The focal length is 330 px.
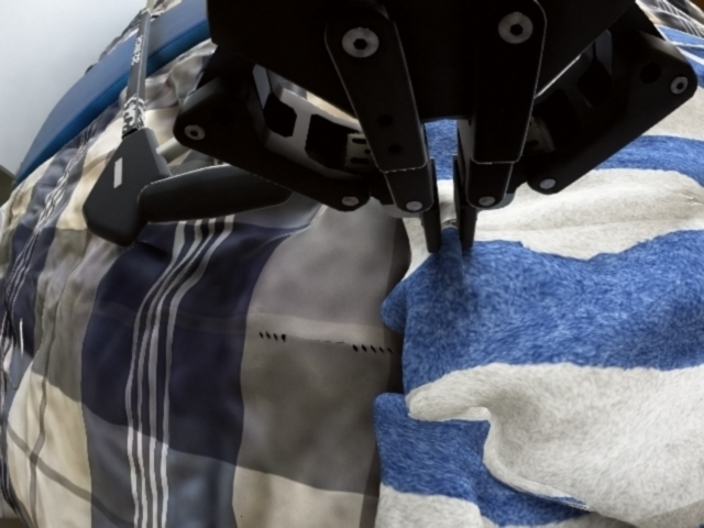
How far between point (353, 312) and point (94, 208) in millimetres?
187

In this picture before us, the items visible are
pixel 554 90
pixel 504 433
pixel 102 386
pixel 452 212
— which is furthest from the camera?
pixel 102 386

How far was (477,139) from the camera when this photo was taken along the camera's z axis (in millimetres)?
64

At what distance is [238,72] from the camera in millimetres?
63

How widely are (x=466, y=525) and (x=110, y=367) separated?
218 millimetres

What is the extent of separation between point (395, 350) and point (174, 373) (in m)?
0.123

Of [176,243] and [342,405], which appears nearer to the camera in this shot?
[342,405]

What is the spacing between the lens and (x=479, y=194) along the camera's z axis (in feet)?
0.290

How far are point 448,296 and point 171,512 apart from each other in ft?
0.619

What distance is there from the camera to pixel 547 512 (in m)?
0.080

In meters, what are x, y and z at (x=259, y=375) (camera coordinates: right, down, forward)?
(-0.046, 0.055, 0.154)

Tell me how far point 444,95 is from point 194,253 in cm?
19.5

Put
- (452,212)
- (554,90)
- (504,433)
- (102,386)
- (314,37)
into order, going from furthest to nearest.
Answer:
(102,386) > (452,212) > (504,433) > (554,90) > (314,37)

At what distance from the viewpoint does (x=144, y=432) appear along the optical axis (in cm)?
15.6

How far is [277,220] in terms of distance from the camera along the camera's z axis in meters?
0.211

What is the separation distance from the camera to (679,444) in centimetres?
6.4

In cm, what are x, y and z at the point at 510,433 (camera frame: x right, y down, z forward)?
(5.6, 5.9, 9.7)

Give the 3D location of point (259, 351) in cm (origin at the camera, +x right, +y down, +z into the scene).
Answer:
(-4.6, 4.3, 15.6)

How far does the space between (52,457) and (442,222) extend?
0.341 meters

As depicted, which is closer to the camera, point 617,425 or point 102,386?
point 617,425

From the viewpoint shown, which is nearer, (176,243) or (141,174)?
(141,174)

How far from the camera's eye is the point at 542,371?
0.329 feet

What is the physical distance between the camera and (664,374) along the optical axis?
0.082 metres
